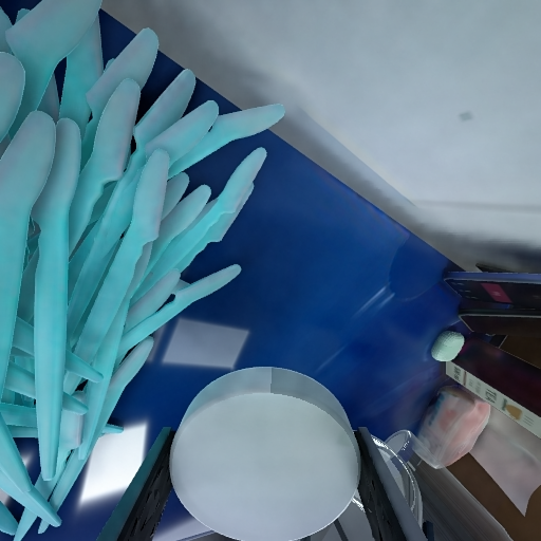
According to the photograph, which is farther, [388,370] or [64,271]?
[388,370]

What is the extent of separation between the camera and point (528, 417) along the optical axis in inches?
10.05

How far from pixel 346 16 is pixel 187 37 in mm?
105

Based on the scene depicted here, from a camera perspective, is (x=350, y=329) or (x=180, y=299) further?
(x=350, y=329)

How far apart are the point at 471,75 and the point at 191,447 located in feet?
0.61

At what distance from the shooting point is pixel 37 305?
0.09 meters

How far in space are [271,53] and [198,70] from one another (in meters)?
0.08

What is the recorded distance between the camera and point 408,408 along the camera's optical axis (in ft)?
1.11

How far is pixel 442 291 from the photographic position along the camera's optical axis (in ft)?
0.86

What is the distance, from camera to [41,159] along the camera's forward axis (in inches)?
3.20

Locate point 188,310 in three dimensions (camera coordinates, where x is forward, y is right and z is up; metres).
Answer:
(0.147, -0.056, -0.027)

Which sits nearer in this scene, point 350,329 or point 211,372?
point 211,372

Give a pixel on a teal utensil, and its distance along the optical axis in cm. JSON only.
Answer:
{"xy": [51, 377], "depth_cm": 8.9}

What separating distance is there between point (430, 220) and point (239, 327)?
24.7 cm

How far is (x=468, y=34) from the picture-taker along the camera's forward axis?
74mm

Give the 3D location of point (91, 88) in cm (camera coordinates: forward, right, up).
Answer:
(9.2, -7.6, 7.7)

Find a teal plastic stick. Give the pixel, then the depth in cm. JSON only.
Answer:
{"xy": [111, 141], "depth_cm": 9.3}

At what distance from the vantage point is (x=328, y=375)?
23.2 cm

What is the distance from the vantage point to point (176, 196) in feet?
0.38
